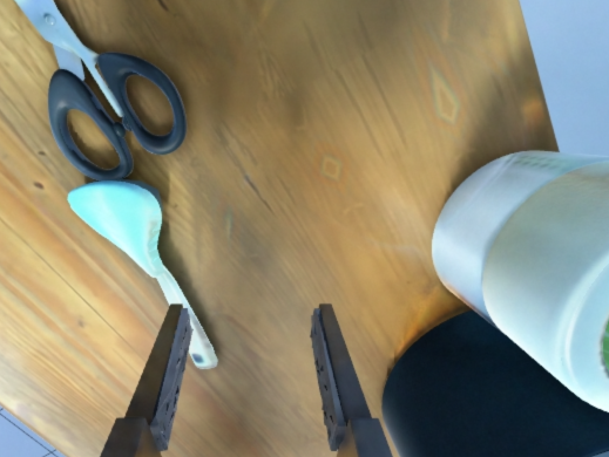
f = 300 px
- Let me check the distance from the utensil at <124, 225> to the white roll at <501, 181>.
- In the real scene, the utensil at <124, 225> and the white roll at <501, 181> are separated by 20.3cm, point to point.
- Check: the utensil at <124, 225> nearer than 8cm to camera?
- No
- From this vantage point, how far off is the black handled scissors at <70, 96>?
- Looking through the camera, the black handled scissors at <70, 96> is about 12.7cm away.
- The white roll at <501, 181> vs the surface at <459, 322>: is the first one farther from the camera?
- No
